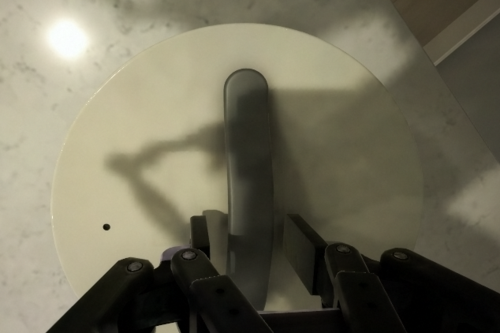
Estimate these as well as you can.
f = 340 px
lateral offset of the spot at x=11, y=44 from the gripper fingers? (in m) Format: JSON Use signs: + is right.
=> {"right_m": -0.169}
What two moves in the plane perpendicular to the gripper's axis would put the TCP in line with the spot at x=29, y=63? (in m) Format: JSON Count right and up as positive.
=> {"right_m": -0.156, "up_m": 0.089}
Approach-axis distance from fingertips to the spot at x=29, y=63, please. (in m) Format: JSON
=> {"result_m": 0.140}
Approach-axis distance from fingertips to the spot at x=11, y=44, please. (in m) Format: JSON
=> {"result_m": 0.140}
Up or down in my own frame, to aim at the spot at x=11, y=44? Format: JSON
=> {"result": "up"}
